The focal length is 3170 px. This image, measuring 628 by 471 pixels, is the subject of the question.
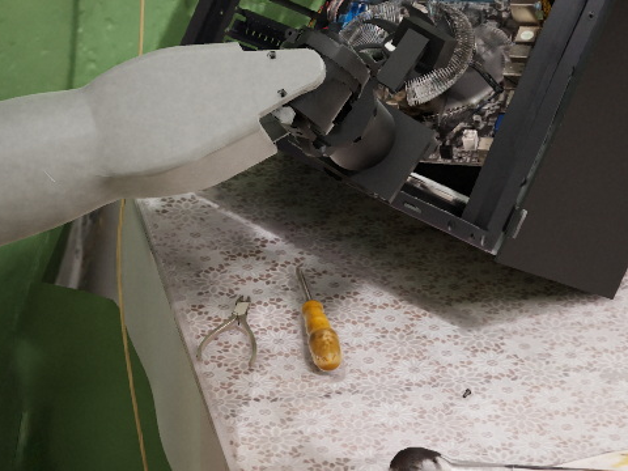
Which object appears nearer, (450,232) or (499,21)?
(450,232)

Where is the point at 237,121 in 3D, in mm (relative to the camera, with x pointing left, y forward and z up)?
(56, 2307, 83)

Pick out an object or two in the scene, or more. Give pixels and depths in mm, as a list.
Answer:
- silver nippers (240, 314): 2604 mm
- yellow screwdriver (325, 335): 2544 mm

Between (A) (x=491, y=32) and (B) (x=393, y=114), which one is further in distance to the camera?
(A) (x=491, y=32)

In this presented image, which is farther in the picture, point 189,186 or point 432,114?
point 432,114

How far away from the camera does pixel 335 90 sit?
233.1 cm

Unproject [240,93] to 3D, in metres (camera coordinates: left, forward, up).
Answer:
(0.054, 2.311, 0.103)

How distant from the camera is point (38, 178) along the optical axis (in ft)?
7.618

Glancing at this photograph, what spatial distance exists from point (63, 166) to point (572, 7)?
18.08 inches

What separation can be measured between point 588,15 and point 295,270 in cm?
35.0

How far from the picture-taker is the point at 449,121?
8.755 feet

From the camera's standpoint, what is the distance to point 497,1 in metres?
2.747

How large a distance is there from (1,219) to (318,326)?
338mm

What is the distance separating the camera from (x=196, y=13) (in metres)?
2.727

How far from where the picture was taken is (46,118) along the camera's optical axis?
7.642ft

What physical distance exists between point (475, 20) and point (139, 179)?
516 millimetres

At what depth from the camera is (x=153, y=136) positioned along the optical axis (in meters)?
2.314

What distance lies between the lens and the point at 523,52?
2691 mm
